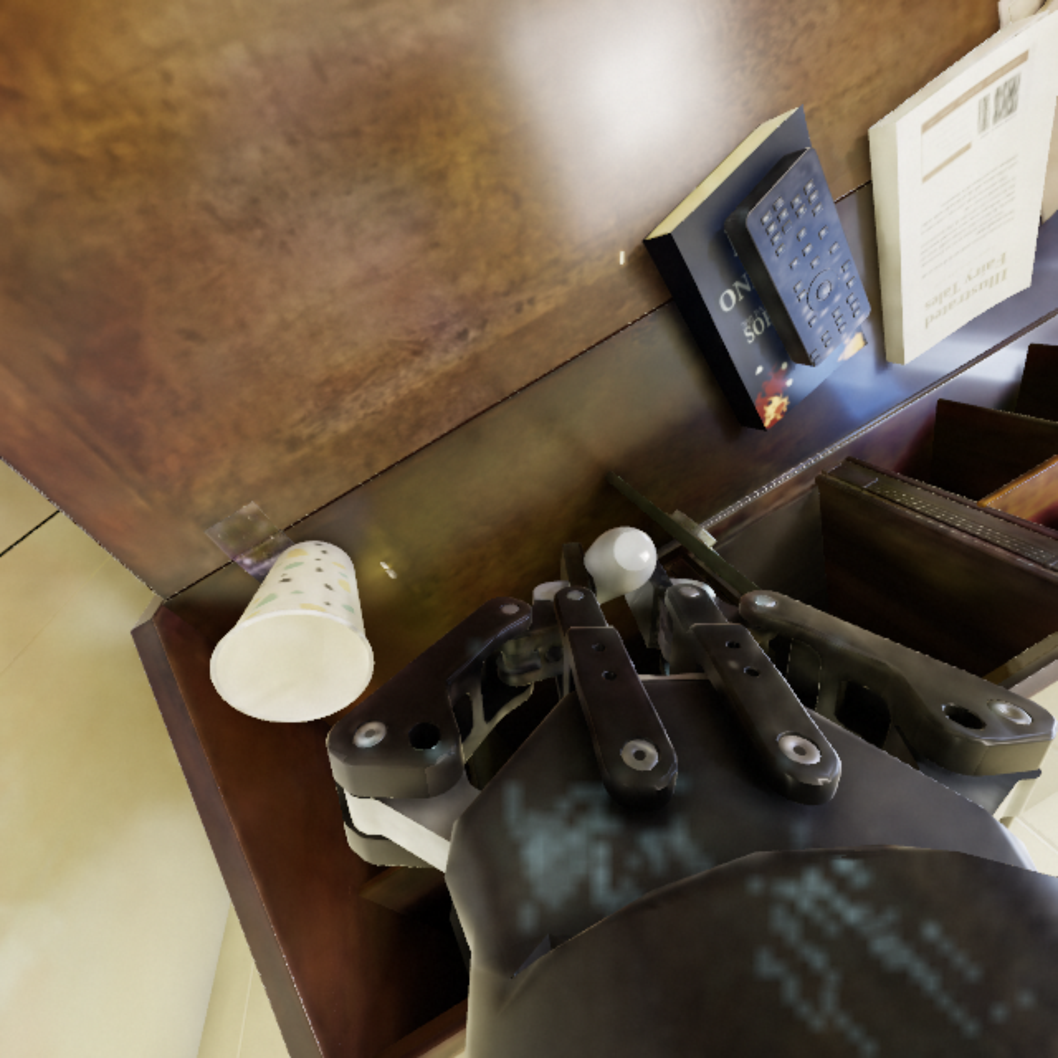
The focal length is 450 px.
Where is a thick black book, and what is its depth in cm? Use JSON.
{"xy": [746, 349], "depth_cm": 35.6}
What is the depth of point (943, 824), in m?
0.065
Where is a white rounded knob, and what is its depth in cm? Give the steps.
Location: (629, 557)
Edge pixels: (608, 531), (633, 591)
Apparent size = √((633 - 608)² + (591 - 531)²) = 65 px
True size ≈ 1.9 cm
Distance from the camera = focal length · true size / apparent size = 450 · 1.9 / 65 = 13.2 cm
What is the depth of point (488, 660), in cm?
12.6
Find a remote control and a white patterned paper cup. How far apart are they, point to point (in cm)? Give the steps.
Remote control: pixel (804, 253), depth ≈ 30.6 cm
White patterned paper cup: pixel (324, 658), depth ≈ 33.1 cm
Offset in the image plane ≈ 44.2 cm
Depth offset = 33.1 - 30.6 = 2.5 cm
Straight-line distance = √(offset in the image plane² + depth offset²) = √(44.2² + 2.5²) = 44.3 cm
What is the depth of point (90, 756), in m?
0.661
